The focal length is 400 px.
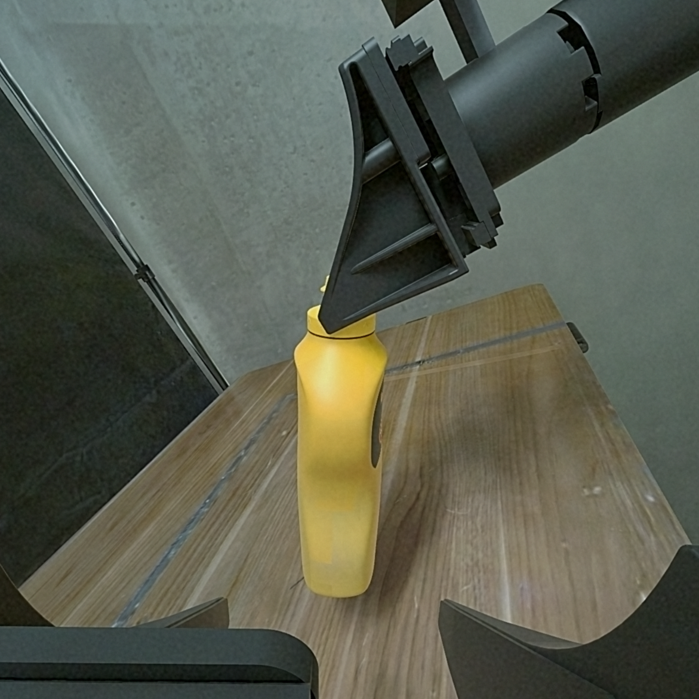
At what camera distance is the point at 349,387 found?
213 mm

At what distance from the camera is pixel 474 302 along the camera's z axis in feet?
2.63

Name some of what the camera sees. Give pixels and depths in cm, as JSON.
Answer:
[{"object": "yellow mustard bottle", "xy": [329, 476], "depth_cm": 22.4}]

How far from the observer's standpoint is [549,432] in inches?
15.21

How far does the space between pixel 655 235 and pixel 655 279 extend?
78 millimetres

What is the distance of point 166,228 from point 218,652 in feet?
3.45

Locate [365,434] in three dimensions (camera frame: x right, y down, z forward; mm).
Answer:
(8, 45, 214)

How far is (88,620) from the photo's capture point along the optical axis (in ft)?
1.34

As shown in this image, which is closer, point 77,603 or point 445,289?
point 77,603

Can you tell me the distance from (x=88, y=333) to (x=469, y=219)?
0.78 meters

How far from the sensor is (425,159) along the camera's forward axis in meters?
0.17

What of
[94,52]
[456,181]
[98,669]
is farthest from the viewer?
[94,52]

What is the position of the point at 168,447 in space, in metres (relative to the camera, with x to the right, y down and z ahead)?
(-0.355, 0.193, 0.772)

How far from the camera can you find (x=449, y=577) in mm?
293

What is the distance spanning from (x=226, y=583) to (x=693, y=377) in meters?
0.88

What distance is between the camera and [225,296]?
3.208 ft

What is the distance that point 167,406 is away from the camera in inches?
33.88

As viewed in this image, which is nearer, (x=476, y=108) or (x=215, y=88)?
(x=476, y=108)
